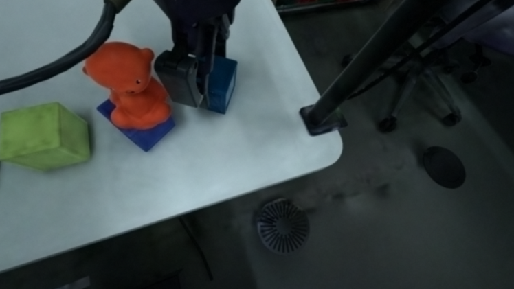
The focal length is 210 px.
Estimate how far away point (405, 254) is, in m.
0.83
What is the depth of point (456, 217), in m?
0.91
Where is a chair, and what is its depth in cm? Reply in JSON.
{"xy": [500, 23], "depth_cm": 72.6}
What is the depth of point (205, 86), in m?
0.21
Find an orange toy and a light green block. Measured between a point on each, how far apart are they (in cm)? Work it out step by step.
Orange toy: at (107, 67), depth ~ 16.5 cm
Light green block: at (20, 132), depth ~ 21.1 cm
Difference across the image ~ 12.9 cm
Depth difference = 21.1 - 16.5 = 4.6 cm
Straight-line distance = sqrt(difference across the image**2 + depth difference**2) = sqrt(12.9**2 + 4.6**2) = 13.7 cm
